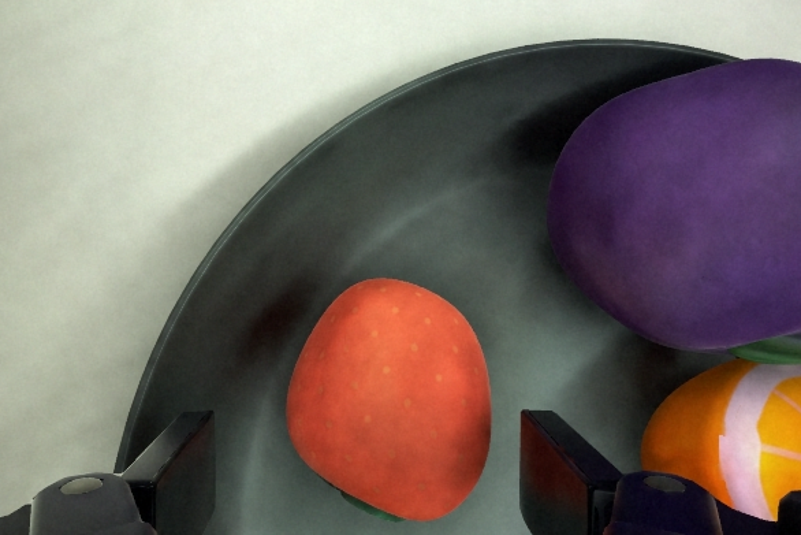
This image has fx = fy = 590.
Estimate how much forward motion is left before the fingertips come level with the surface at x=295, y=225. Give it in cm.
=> Approximately 2.7cm.
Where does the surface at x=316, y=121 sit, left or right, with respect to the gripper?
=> Left.
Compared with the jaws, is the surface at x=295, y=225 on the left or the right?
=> Left.
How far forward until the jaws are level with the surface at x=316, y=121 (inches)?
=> Approximately 2.1in.
